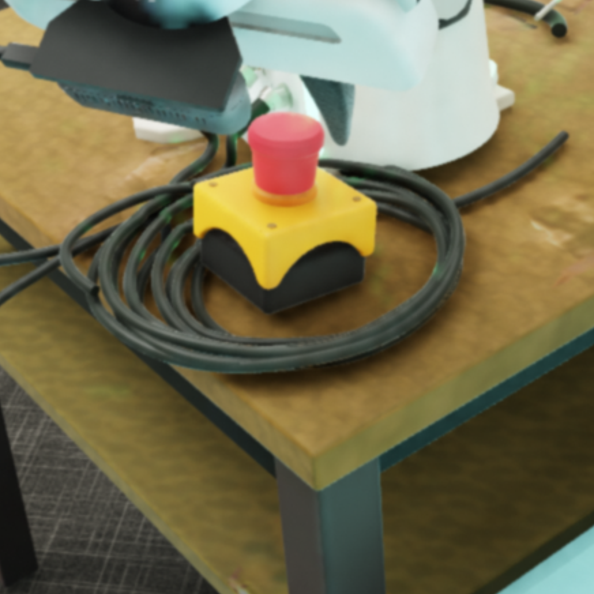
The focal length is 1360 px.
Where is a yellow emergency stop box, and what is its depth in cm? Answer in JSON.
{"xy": [285, 206], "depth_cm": 73.4}
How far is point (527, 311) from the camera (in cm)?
73.0
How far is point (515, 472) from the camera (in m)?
0.89
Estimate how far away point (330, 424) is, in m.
0.67
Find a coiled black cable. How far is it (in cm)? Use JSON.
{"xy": [209, 341], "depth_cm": 70.1}
